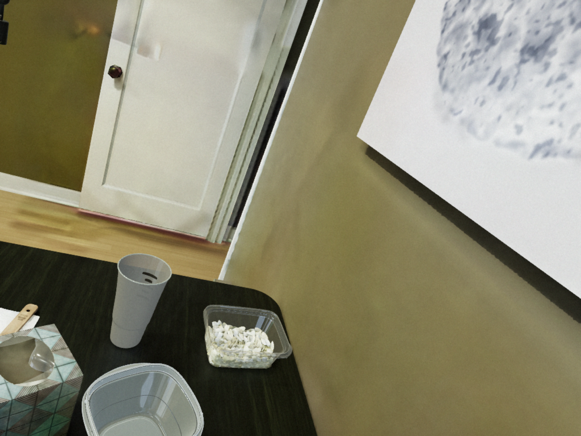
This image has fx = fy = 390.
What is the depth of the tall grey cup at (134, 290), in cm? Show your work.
Physical size: about 18.3 cm
Edges: (110, 340), (151, 255)
Size in the image = sqrt((151 - 110)^2 + (340 - 255)^2) = 94 px
Depth = focal length * physical size / size in the image = 390 * 18.3 / 94 = 75.9 cm
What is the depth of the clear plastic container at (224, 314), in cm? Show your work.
Physical size: about 13.6 cm
Edges: (246, 367), (248, 307)
Size in the image = sqrt((248 - 246)^2 + (367 - 307)^2) = 60 px
Depth = focal length * physical size / size in the image = 390 * 13.6 / 60 = 88.4 cm
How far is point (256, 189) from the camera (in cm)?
172.6
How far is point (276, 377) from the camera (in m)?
0.859
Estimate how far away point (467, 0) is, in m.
0.606
